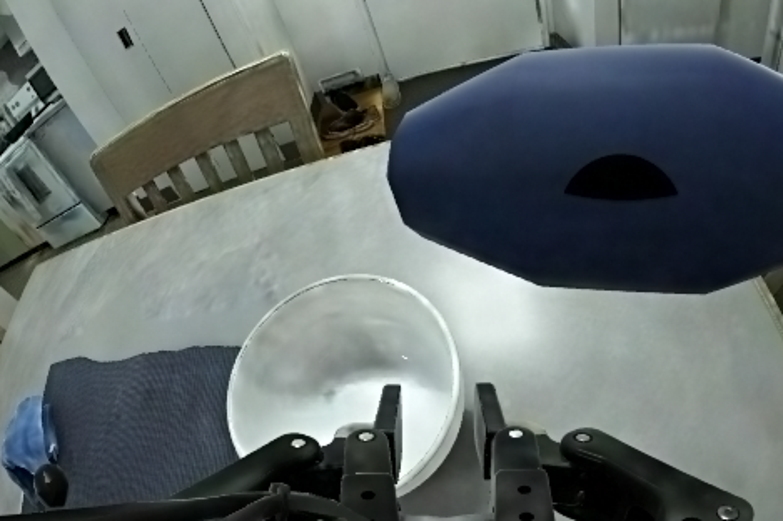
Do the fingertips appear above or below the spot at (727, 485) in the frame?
Above

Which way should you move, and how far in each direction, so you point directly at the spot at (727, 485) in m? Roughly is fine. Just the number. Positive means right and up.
[+0.19, -0.10]

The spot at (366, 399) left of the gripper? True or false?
True

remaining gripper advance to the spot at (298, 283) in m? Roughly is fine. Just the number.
0.23

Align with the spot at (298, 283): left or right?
left

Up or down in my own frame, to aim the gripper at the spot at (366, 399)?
down

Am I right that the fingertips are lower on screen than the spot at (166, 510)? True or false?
False

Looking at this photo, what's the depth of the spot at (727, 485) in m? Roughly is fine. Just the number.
0.17

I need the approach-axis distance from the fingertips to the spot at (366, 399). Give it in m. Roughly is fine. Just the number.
0.13

